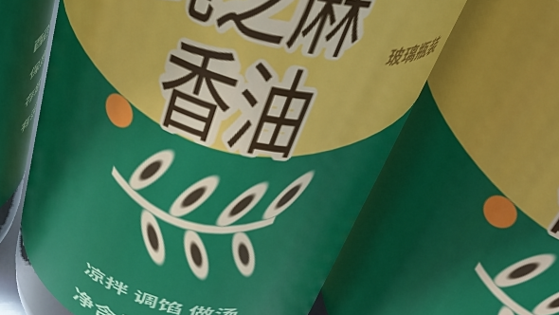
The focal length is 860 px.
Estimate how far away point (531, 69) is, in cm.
12.2
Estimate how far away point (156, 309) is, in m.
0.146
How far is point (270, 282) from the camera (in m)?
0.145
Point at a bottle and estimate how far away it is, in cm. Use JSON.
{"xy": [176, 137], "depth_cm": 12.5}
